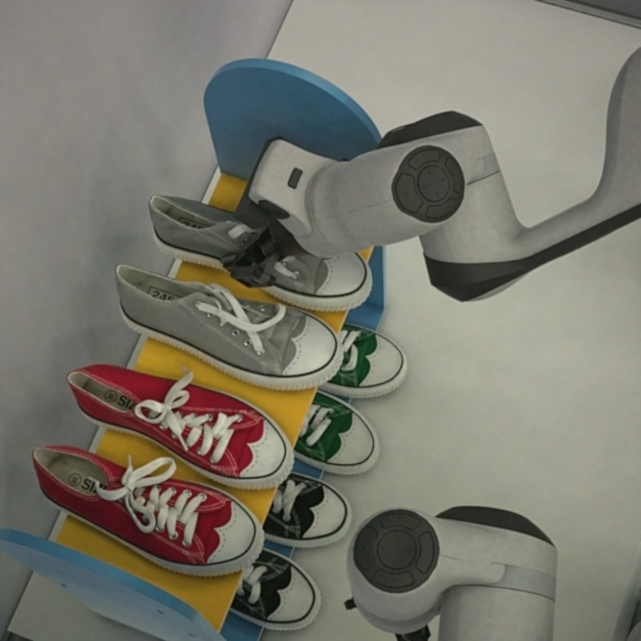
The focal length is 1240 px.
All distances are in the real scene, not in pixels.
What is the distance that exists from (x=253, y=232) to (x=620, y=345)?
56.8cm

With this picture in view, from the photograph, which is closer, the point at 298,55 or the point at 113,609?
the point at 113,609

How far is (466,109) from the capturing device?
177.8 cm

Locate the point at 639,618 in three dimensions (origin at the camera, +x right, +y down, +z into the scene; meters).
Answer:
(0.393, 0.367, 1.522)

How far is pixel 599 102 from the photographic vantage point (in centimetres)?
176.9

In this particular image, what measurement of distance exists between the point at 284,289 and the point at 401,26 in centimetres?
64.7

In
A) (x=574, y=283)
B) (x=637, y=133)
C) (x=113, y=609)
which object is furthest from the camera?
(x=574, y=283)

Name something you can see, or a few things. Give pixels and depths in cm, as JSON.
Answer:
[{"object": "grey shoe", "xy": [228, 344], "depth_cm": 131.9}, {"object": "red shoe", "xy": [135, 515], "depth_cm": 125.0}]

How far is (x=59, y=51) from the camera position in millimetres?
1194

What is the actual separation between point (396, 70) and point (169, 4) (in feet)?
1.586

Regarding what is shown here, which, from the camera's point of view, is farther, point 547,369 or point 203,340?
point 547,369

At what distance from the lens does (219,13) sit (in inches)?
62.51

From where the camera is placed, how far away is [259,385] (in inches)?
52.94

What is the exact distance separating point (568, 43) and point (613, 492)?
669mm

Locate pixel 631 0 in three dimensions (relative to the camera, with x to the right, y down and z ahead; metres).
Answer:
(0.470, -0.484, 1.872)

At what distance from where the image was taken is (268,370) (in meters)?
1.319

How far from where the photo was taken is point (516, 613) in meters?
1.005

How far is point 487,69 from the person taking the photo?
180.1 centimetres
